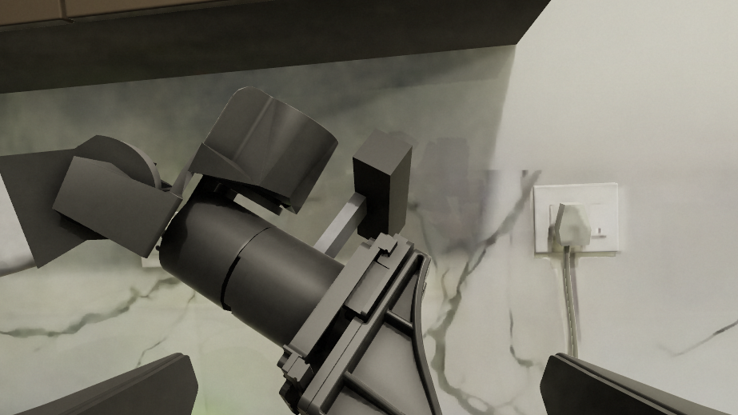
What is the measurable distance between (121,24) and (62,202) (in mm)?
300

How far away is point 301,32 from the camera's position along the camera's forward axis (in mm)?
557

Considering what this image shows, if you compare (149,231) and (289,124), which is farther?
(289,124)

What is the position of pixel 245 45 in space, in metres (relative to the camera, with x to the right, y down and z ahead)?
(-0.147, -0.193, 0.605)

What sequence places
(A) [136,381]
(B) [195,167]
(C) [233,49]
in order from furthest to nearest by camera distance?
(C) [233,49], (B) [195,167], (A) [136,381]

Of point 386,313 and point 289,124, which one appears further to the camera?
point 289,124

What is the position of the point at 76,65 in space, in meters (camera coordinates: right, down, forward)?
(-0.375, -0.182, 0.647)

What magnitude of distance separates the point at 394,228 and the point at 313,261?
0.086 m

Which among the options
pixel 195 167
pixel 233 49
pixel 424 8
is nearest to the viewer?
pixel 195 167

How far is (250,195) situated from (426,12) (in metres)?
0.313

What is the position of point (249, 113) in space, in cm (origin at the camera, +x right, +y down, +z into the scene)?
(-6.9, -5.4, 29.2)

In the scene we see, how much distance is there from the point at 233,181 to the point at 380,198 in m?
0.087

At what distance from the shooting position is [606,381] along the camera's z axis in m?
0.082

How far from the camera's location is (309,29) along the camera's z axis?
54.9cm

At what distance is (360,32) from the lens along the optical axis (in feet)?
1.890

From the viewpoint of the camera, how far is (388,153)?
11.45 inches

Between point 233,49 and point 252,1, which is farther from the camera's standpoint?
point 233,49

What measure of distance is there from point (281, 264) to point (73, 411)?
208 millimetres

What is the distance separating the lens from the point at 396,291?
0.267 meters

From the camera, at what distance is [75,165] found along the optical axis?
249mm

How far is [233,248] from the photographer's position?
0.279 meters

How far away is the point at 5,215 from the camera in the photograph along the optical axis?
24.2 centimetres

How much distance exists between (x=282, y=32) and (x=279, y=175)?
0.316 m
